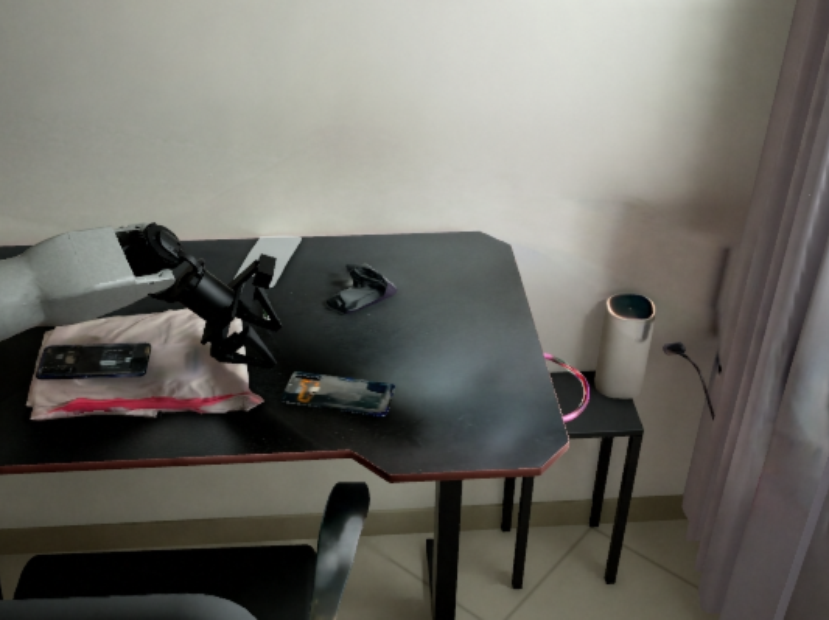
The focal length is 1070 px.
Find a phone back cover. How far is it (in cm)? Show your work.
Position in the image: (358, 389)
Endpoints: (286, 385), (391, 400)
Size in the image = sqrt((391 - 286)^2 + (400 - 385)^2) = 106 px
Physical size ≈ 15.8 cm
Depth = focal length * physical size / size in the image = 1070 * 15.8 / 106 = 159.5 cm
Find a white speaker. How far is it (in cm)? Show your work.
Position in the image: (629, 361)
Endpoints: (616, 397), (633, 294)
Size in the image = sqrt((633 - 616)^2 + (397 - 294)^2) = 104 px
Physical size ≈ 20.7 cm
Depth = focal length * physical size / size in the image = 1070 * 20.7 / 104 = 213.0 cm
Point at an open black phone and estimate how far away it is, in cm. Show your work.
Position in the image: (92, 361)
Endpoints: (39, 362), (149, 359)
Size in the image = sqrt((149 - 39)^2 + (362 - 359)^2) = 110 px
Physical size ≈ 16.2 cm
Depth = focal length * physical size / size in the image = 1070 * 16.2 / 110 = 157.6 cm
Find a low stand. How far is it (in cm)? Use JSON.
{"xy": [605, 424], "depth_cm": 202.0}
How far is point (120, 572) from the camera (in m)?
1.678
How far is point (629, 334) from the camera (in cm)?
199.0
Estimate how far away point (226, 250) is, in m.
1.864
